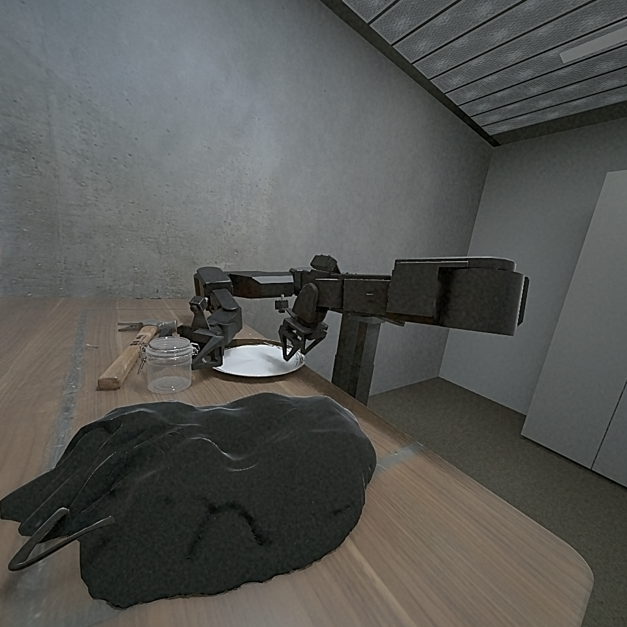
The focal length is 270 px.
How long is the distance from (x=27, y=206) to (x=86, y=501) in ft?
4.056

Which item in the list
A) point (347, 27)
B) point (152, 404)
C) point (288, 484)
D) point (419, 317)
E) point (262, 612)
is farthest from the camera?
point (347, 27)

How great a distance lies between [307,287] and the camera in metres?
0.578

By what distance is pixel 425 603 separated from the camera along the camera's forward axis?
226mm

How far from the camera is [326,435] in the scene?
356 millimetres

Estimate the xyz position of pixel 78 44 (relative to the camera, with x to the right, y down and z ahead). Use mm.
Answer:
(-823, -942, 1000)

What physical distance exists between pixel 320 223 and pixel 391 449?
151.9 centimetres

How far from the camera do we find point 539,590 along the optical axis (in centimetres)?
24.4

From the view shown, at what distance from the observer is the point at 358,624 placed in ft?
0.684

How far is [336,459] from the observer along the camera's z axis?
32.9 centimetres

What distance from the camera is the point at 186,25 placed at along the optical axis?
1149 millimetres

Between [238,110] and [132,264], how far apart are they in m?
0.880

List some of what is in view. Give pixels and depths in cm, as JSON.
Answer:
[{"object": "hammer", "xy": [116, 372], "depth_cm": 51.0}, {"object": "clear container", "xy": [172, 356], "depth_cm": 49.3}]

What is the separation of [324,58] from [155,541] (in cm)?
202.5

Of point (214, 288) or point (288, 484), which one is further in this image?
point (214, 288)

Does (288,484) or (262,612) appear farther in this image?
(288,484)

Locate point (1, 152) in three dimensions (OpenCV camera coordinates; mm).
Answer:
(-1049, -539, 955)

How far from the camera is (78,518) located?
0.259 m
